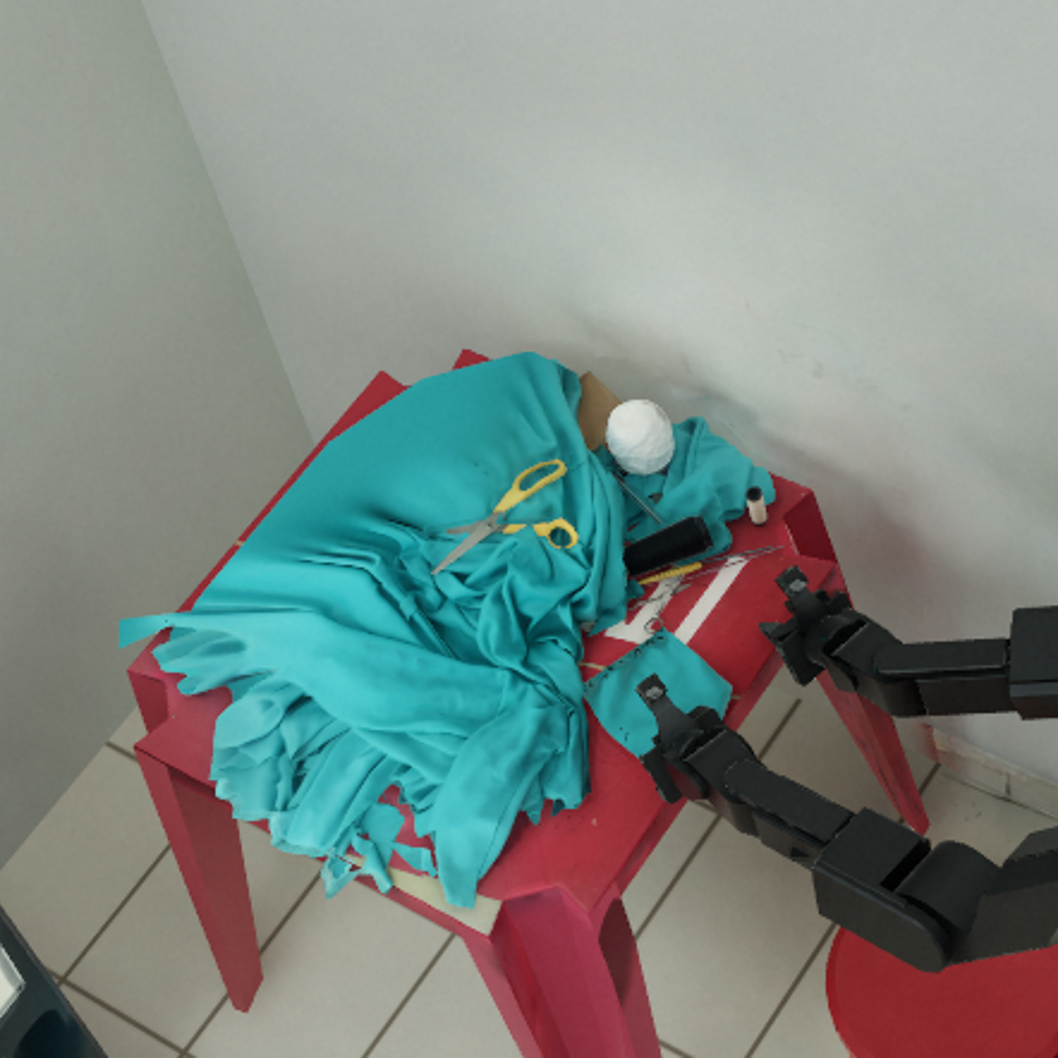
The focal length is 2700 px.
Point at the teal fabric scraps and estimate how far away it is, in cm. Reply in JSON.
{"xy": [381, 838], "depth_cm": 311.1}
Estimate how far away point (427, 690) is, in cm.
318.5
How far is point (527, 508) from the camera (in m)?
3.261
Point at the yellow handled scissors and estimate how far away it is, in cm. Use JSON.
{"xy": [475, 532], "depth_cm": 325.3}
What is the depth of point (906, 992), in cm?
317.3
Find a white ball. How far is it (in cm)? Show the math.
Location: (642, 453)
Endpoints: (624, 404), (657, 471)
Span in the image = √((657 - 624)² + (471 - 404)²) = 75 px
Real span ≈ 9.2 cm
Distance = focal length × real span / span in the image = 2700 × 9.2 / 75 = 331.2 cm
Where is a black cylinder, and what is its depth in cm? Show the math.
Location: (683, 542)
Endpoints: (625, 567), (707, 529)
Span in the image = √((707 - 625)² + (567 - 529)²) = 90 px
Real span ≈ 10.9 cm
Distance = focal length × real span / span in the image = 2700 × 10.9 / 90 = 327.0 cm
